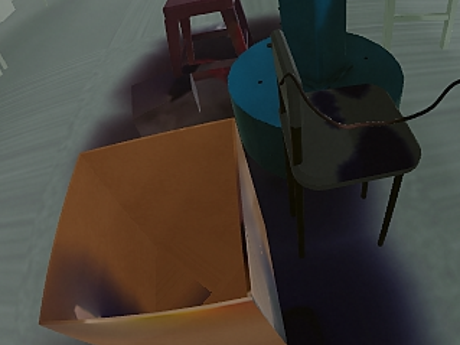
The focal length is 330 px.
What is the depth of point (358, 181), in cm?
55.2
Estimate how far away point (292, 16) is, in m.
0.807
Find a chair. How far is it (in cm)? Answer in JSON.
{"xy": [364, 150], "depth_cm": 57.2}
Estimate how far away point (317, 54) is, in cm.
84.1
